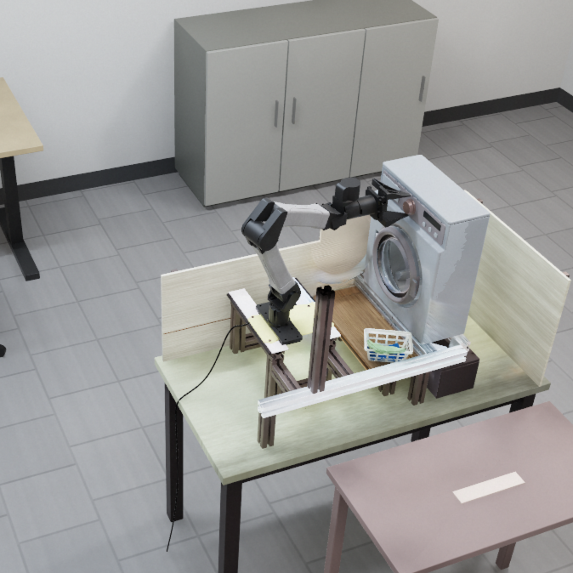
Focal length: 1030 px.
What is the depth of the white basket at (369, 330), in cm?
306.9
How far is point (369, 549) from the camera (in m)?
3.68
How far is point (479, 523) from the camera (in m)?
2.82
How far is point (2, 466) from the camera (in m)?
3.97
